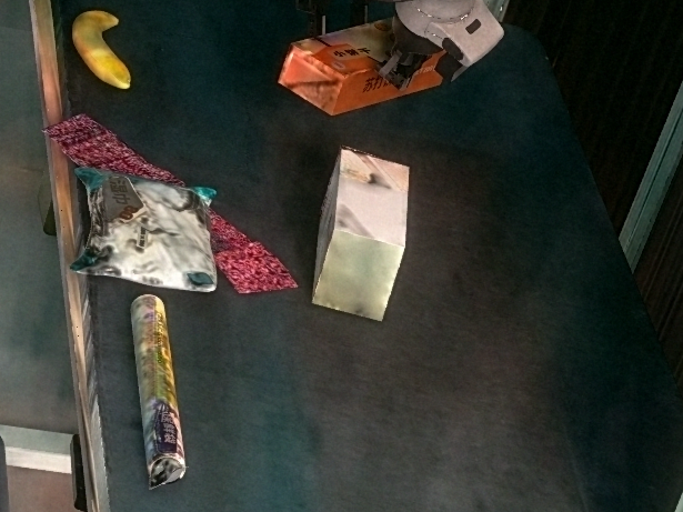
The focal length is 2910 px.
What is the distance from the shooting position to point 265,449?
3.088m

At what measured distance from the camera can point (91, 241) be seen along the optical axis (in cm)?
330.0

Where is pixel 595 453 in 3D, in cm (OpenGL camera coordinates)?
(28.7, -22.3, -328.1)

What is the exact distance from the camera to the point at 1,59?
529.5 centimetres

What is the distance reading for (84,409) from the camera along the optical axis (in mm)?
3112

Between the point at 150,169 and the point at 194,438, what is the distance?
22.06 inches

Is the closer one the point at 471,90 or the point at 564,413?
the point at 564,413

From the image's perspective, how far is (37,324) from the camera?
14.962 feet

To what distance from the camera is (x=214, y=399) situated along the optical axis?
3143mm

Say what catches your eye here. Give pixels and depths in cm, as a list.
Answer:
- yellow banana [91,51]: 370.6 cm
- white box [350,232]: 333.1 cm
- pink mottled strip [82,123]: 358.4 cm

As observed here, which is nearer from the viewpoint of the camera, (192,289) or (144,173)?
(192,289)

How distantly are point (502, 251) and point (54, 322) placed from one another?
115.9 cm

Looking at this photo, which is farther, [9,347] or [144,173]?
[9,347]

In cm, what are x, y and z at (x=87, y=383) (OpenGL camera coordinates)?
(-27.6, -13.9, -315.1)

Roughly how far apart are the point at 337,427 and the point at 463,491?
0.156m

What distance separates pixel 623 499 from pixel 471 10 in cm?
60.4

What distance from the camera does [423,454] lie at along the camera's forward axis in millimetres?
3171

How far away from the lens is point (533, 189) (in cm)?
380.4
